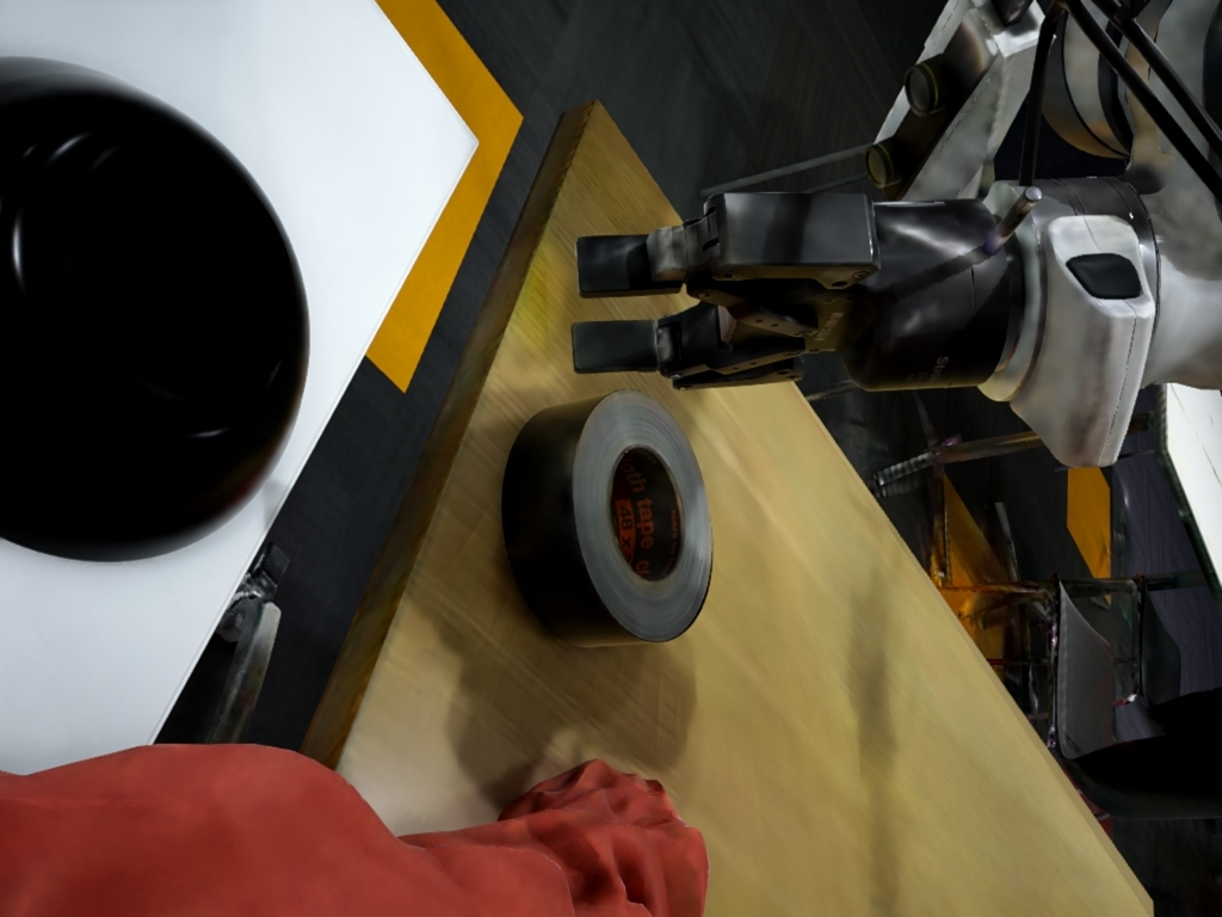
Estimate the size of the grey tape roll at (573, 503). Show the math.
Real span ≈ 13.9 cm
Edges: (585, 397), (626, 644)
Span in the image = sqrt((626 - 585)^2 + (644 - 397)^2) = 250 px
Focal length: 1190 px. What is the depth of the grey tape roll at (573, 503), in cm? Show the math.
Depth = focal length * real span / span in the image = 1190 * 13.9 / 250 = 66.2 cm
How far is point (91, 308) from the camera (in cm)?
40.0
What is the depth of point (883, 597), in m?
1.076
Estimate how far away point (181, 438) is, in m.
0.439
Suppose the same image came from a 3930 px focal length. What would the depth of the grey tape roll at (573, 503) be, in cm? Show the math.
Depth = focal length * real span / span in the image = 3930 * 13.9 / 250 = 218.5 cm
